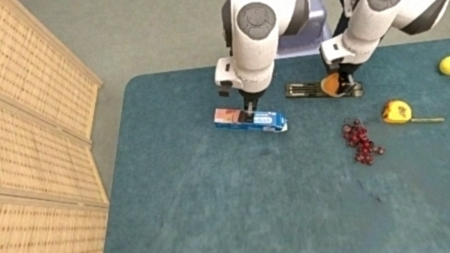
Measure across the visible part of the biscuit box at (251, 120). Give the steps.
Physical size: about 23.2 cm
Endpoints: (215, 118), (285, 122)
Size in the image = sqrt((285 - 215)^2 + (122 - 118)^2) = 70 px
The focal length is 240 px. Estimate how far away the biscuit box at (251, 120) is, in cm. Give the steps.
Distance from the camera = focal length * physical size / size in the image = 240 * 23.2 / 70 = 79.5 cm
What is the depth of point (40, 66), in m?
1.332
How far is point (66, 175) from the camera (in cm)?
124.9
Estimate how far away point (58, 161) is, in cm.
125.2
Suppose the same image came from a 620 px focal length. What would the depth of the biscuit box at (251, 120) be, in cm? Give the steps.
Distance from the camera = focal length * physical size / size in the image = 620 * 23.2 / 70 = 205.5 cm
